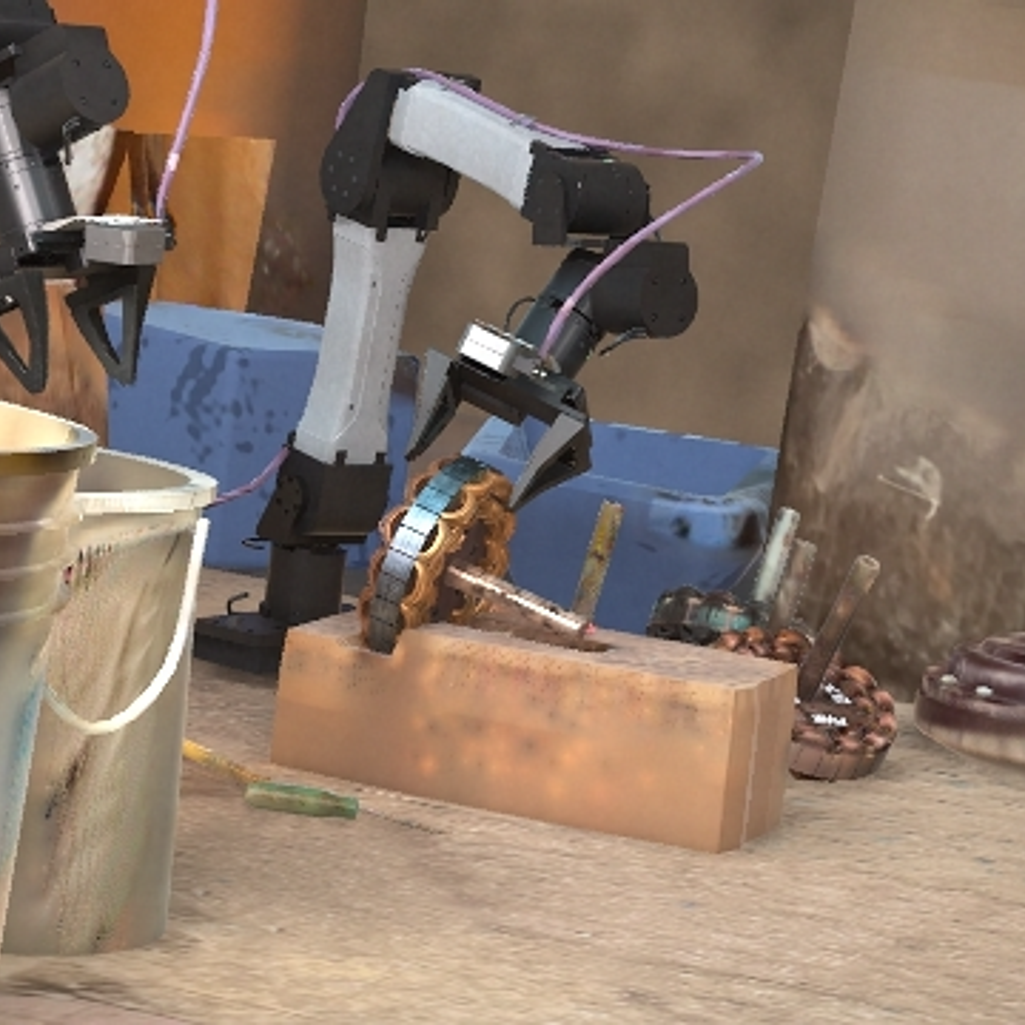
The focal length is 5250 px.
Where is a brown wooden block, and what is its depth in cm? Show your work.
Location: (456, 696)
Opposite edges: (279, 669), (787, 764)
Size in the image = sqrt((787 - 279)^2 + (764 - 669)^2) = 517 px
Real size: about 37.9 cm
Depth = focal length * real size / size in the image = 5250 * 37.9 / 517 = 384.9 cm
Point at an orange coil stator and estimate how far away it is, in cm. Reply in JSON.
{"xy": [585, 596], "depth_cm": 433.0}
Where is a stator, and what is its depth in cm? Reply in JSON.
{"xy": [422, 565], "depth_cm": 381.4}
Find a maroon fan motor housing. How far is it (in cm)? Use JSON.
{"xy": [980, 693], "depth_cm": 415.8}
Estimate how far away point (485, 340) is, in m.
3.82
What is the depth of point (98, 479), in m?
3.38
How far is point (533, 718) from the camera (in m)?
3.78
